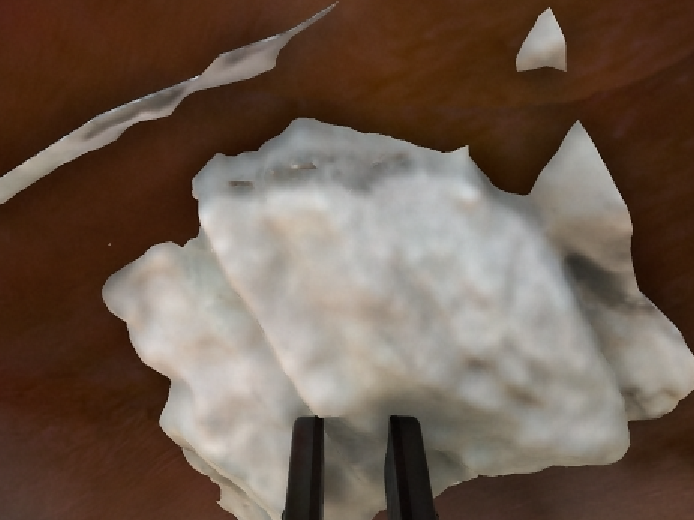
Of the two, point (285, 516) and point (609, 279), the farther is point (609, 279).
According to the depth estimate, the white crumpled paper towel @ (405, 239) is 9.4 centimeters from the camera.
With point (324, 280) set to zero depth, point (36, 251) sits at 2.5 centimeters.
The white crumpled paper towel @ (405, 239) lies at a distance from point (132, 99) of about 5.8 centimeters.
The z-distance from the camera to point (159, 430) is 15.0 centimeters.
